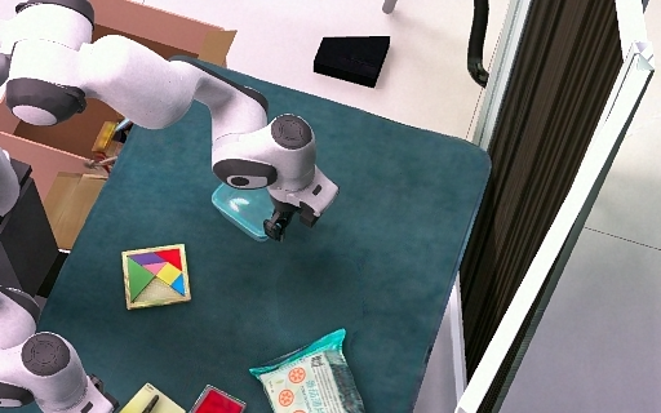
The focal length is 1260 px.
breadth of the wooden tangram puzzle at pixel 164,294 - 0.4 ft
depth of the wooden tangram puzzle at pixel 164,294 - 7.8 ft
